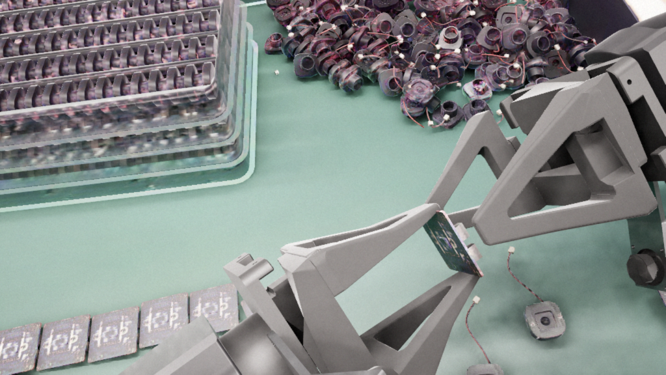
Q: What is the distance between the camera and the dark circuit board at <452, 241>? (in inches)
A: Around 11.3 inches.
Q: What is the distance between the camera and the point at <185, 328>? (in inches)
A: Around 10.8 inches.
Q: What is the distance between the camera and the point at <186, 329>? (in inches)
A: Around 10.6 inches.
Q: What is the distance between the camera and the point at <36, 221>? (in inches)
A: Around 20.4 inches.
Q: What is the distance between the camera and the point at <626, 136>? (in inches)
A: Around 10.3 inches.
